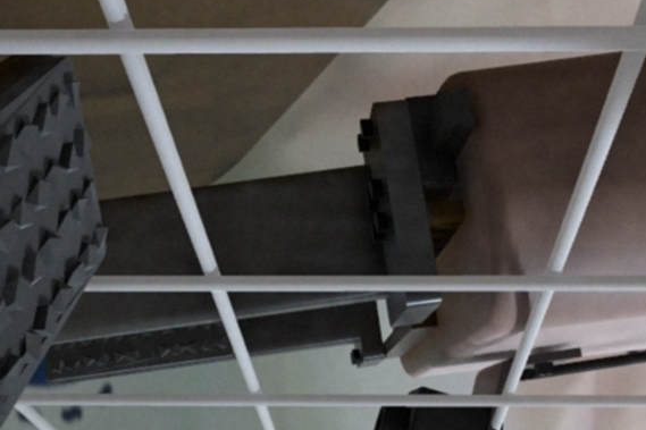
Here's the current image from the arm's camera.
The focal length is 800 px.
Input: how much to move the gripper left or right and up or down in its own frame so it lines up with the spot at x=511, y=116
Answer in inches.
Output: right 0.7; down 0.5
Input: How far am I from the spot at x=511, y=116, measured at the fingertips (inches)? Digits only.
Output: 1.8
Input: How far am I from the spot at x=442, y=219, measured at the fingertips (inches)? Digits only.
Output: 2.1
